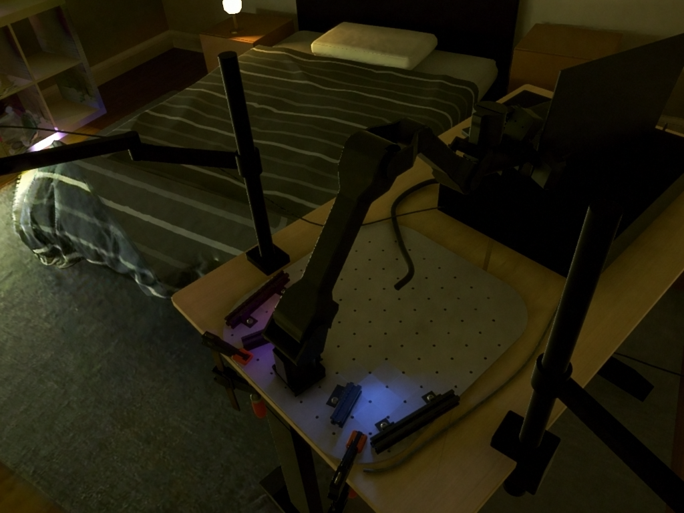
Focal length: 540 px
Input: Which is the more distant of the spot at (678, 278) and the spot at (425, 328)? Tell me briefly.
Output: Probably the spot at (678, 278).
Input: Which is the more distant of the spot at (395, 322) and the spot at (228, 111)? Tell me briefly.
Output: Probably the spot at (228, 111).
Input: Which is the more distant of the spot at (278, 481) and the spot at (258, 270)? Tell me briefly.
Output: Probably the spot at (278, 481).
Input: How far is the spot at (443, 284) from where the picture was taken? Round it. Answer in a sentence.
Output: The spot at (443, 284) sits about 102 cm away.
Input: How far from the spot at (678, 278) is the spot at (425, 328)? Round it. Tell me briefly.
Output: Around 167 cm.
